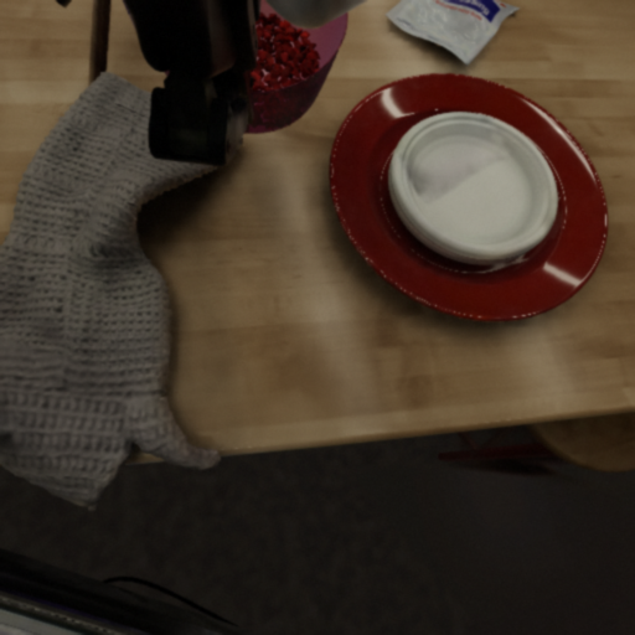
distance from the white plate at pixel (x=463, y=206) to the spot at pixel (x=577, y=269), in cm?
11.2 cm
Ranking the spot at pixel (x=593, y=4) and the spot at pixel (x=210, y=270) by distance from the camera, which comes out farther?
The spot at pixel (x=593, y=4)
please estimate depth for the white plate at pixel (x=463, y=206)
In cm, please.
35.0 cm
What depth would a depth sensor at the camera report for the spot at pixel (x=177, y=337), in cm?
30.4 cm
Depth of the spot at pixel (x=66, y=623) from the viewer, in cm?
31.9 cm
